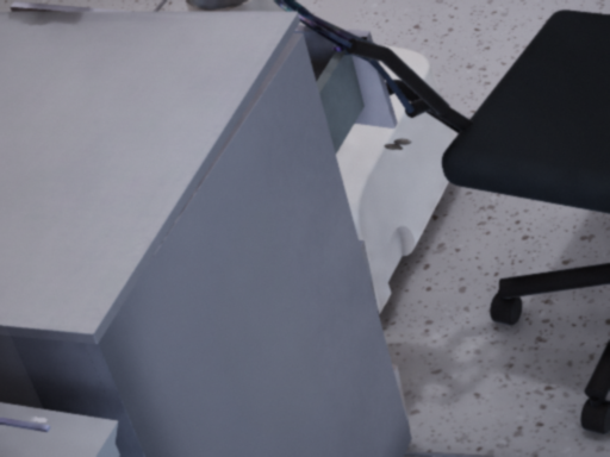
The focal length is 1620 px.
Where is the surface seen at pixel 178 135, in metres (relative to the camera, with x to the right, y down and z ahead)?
(-0.156, -0.115, 1.988)

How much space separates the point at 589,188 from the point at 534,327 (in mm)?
548

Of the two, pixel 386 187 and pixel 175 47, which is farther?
pixel 386 187

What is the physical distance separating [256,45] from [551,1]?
168.3 cm

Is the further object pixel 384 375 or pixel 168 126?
pixel 384 375

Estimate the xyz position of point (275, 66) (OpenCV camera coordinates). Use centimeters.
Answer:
(-3.8, -21.0, 209.0)

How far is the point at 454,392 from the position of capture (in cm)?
275.4

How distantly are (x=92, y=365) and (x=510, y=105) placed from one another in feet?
3.242

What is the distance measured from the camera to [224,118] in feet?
6.539

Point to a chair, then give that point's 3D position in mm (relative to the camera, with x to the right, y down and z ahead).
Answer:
[546,129], at (365, -150, 2446)

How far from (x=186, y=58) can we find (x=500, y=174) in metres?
0.551

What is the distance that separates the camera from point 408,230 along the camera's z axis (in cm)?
297.4

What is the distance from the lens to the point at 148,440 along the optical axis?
185.1 cm

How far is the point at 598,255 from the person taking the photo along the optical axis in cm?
294.3

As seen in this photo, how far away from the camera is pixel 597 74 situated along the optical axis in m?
2.527

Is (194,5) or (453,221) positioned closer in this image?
(194,5)

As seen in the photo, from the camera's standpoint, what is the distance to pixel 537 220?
305.9cm

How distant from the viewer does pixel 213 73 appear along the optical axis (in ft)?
6.830
